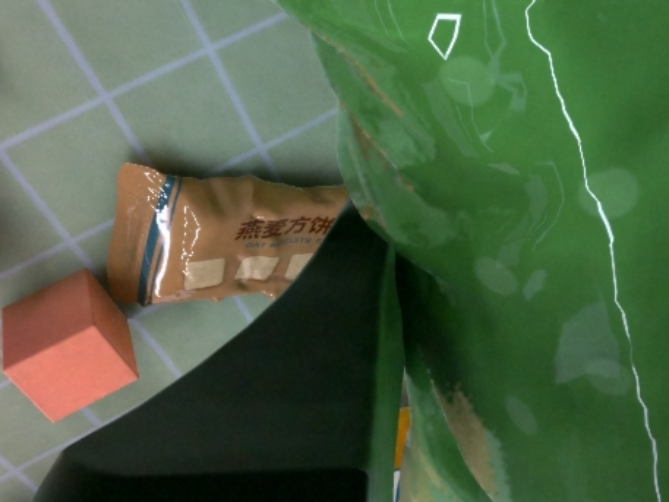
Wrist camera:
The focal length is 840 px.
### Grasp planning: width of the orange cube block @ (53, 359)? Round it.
about 5 cm

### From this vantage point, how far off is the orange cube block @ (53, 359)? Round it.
about 30 cm

